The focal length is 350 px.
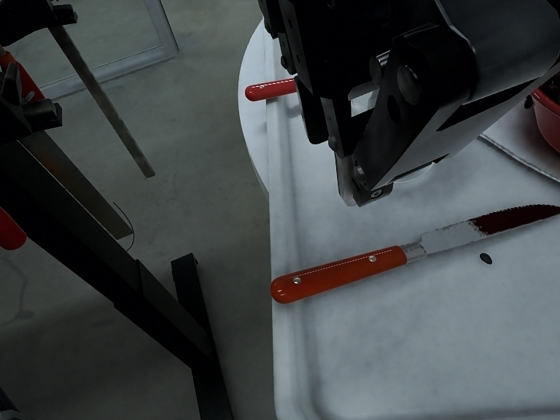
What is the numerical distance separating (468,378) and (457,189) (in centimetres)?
13.8

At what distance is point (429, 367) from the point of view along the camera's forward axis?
0.202 meters

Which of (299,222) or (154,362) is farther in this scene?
(154,362)

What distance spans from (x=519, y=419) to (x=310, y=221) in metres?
0.166

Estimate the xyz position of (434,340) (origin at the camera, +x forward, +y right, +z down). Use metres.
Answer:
(0.211, 0.091, 0.077)

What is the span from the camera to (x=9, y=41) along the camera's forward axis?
0.370m

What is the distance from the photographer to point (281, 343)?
19.6cm

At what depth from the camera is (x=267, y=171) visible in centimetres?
32.1

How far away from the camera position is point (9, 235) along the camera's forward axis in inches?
11.49

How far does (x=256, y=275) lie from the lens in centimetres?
107.6

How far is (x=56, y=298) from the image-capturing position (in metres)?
1.124

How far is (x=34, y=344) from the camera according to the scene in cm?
103.6

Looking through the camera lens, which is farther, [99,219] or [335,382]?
[99,219]

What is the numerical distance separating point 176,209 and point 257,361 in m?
0.627

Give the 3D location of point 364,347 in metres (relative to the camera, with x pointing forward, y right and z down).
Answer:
(0.214, 0.051, 0.083)

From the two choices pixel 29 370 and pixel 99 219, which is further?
pixel 29 370

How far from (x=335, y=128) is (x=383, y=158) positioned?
0.032 m
